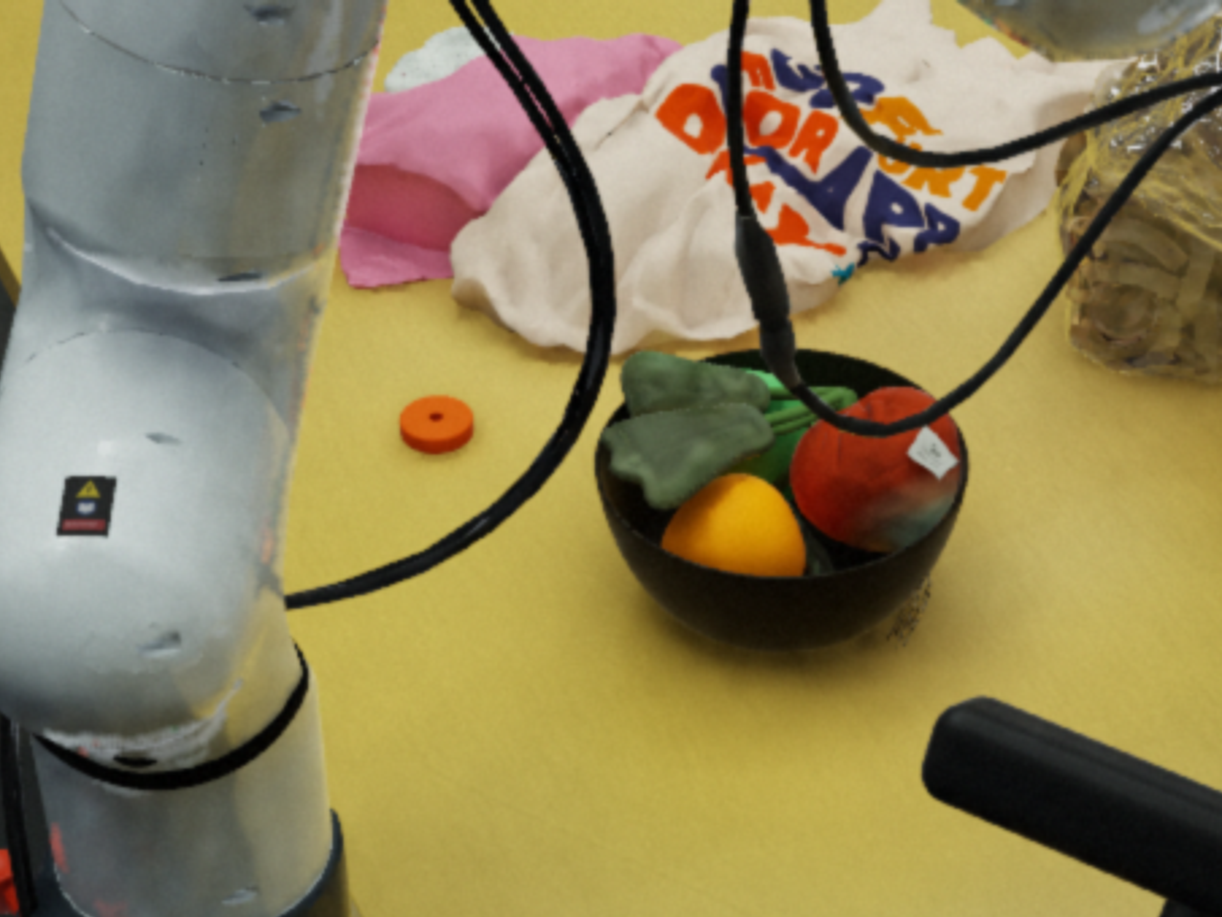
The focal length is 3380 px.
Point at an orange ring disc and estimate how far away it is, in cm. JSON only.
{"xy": [417, 428], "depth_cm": 164.5}
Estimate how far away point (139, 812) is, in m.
1.251
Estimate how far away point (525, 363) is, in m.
1.701
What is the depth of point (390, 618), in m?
1.556
